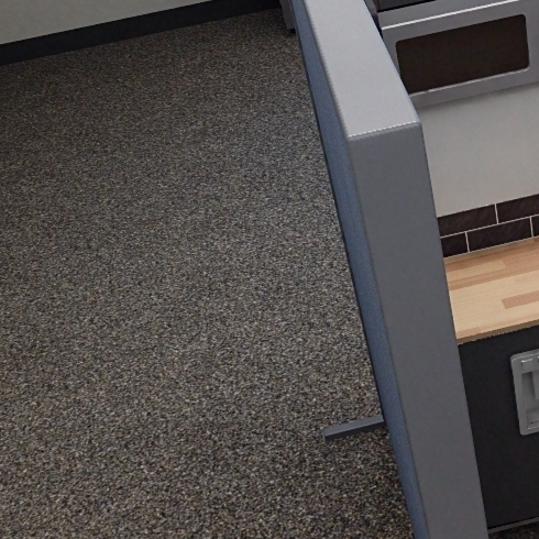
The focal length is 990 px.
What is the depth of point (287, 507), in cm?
212.4
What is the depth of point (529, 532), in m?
1.973
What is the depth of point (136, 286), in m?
2.944
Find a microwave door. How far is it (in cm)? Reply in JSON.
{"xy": [481, 36], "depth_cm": 163.1}
